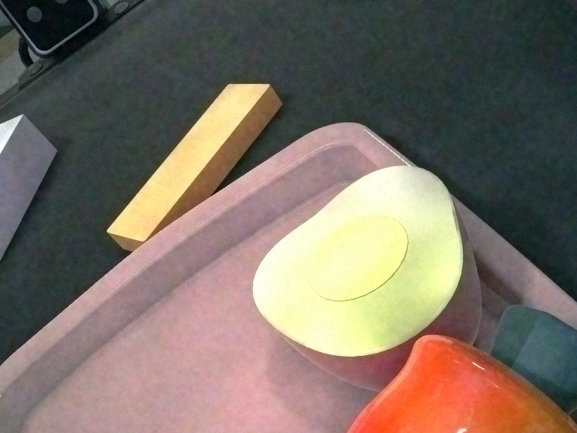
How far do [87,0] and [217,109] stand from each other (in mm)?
186

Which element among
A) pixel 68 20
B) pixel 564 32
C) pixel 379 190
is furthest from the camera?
pixel 68 20

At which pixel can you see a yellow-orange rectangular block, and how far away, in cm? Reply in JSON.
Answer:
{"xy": [171, 193], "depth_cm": 27.4}

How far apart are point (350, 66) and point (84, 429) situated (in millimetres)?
154

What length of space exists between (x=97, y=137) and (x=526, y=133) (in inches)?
8.20

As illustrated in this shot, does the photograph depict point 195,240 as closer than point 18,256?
Yes

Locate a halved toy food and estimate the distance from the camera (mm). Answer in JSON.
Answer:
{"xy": [354, 320], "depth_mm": 158}

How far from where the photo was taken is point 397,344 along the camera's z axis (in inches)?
5.86

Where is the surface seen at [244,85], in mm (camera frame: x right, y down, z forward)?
(-16, -49, 301)

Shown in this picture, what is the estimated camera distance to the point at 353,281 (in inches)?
6.48

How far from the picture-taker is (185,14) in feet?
1.346

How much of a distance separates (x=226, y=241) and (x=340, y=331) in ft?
0.313

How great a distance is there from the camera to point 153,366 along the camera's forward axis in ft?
0.749

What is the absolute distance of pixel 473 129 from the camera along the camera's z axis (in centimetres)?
23.2

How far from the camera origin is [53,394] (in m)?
0.244

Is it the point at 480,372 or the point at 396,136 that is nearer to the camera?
the point at 480,372

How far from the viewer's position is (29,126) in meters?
0.363

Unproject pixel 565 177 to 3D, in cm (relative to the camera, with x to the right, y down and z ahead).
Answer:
(6.9, -1.0, 20.2)

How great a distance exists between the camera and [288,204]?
0.245 metres
